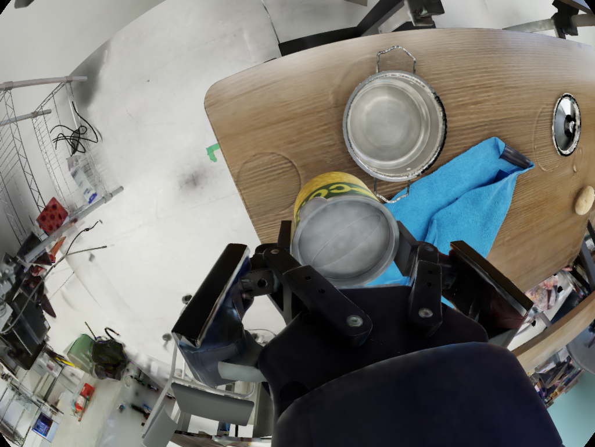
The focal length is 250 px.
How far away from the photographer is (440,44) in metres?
0.175

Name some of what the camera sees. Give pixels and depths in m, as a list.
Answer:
- light brown potato (579,205): 0.229 m
- silver pot lid (563,139): 0.200 m

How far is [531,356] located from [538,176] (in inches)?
10.93

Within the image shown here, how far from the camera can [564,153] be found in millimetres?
208

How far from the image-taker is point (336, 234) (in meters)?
0.150

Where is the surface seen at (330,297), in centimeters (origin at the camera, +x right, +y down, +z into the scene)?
(1.1, 2.5, 8.3)

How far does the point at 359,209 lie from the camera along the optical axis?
14.3 cm

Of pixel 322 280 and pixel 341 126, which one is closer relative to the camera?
pixel 322 280

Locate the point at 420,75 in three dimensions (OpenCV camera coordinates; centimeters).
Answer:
(11.9, -14.3, 19.3)

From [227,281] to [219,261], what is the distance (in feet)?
0.045

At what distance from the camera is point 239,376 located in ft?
0.236

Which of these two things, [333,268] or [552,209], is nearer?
[333,268]

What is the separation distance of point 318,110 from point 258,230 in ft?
0.456

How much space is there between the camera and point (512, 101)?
0.193 m

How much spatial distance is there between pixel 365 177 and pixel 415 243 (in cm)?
12.6

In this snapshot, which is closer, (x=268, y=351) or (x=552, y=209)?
(x=268, y=351)

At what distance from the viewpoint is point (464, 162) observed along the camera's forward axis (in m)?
0.228

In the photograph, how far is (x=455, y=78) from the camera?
0.625ft
